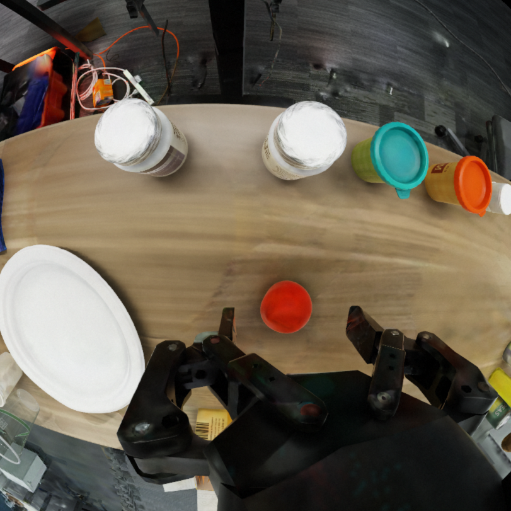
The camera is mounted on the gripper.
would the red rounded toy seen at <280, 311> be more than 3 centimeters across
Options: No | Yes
Yes
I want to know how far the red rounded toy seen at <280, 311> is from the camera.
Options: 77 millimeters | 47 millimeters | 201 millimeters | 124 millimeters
201 millimeters
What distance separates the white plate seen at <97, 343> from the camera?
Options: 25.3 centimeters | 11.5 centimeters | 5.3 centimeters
25.3 centimeters
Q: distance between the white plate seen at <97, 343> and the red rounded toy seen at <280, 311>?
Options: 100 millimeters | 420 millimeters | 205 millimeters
205 millimeters
